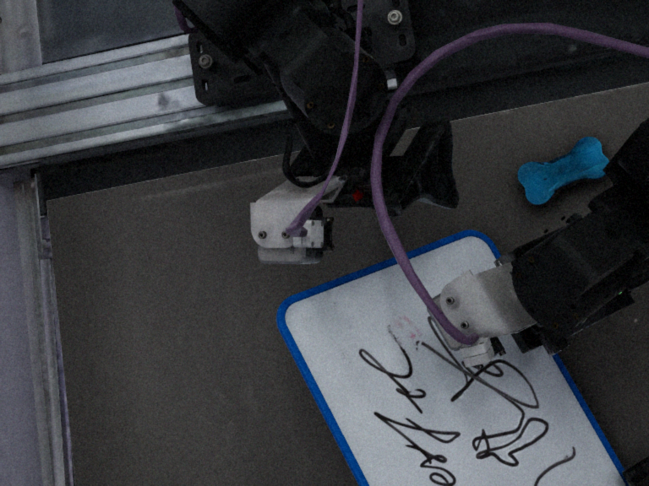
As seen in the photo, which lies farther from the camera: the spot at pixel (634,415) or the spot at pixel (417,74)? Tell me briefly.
Probably the spot at pixel (634,415).

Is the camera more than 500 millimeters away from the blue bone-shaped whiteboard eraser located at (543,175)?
yes

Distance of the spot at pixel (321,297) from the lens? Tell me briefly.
963 millimeters from the camera.

